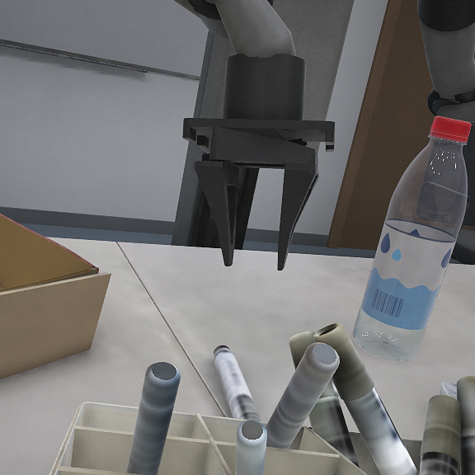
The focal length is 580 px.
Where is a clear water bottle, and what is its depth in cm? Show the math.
Location: (412, 269)
Opposite edges: (378, 356), (450, 140)
Apparent span = √((450 - 378)² + (356 - 140)²) = 228 px
Physical span ≈ 20.4 cm
Distance from the camera = focal length × physical span / apparent span = 580 × 20.4 / 228 = 51.9 cm
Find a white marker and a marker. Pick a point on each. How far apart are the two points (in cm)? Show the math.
White marker: pixel (246, 408), depth ≈ 39.1 cm
Marker: pixel (370, 416), depth ≈ 29.7 cm
Offset in the image plane ≈ 6.3 cm
Depth offset = 39.1 - 29.7 = 9.4 cm
Total distance = √(offset in the image plane² + depth offset²) = √(6.3² + 9.4²) = 11.3 cm
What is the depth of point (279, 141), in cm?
38.4
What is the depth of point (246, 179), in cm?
95.0
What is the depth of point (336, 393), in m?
0.306
